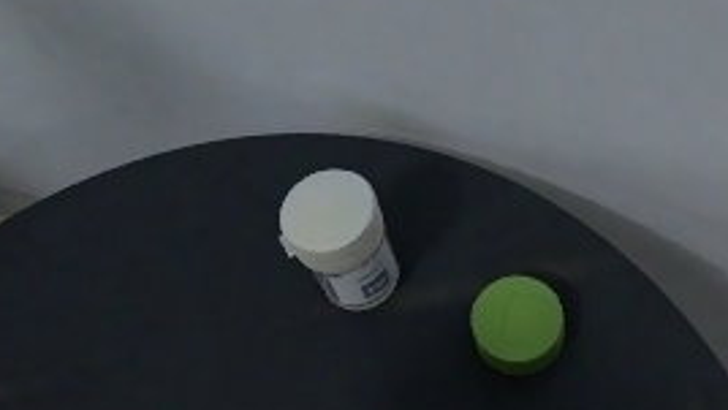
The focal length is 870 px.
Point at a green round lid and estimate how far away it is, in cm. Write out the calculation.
Position in the image: (512, 346)
Opposite edges: (518, 276), (518, 374)
Size in pixels = 374 − 276 = 98 px
Real size ≈ 5.1 cm
Distance = focal length × real size / size in pixels = 870 × 5.1 / 98 = 45.3 cm
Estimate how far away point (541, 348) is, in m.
0.454
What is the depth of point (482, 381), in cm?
47.2
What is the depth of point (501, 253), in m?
0.514
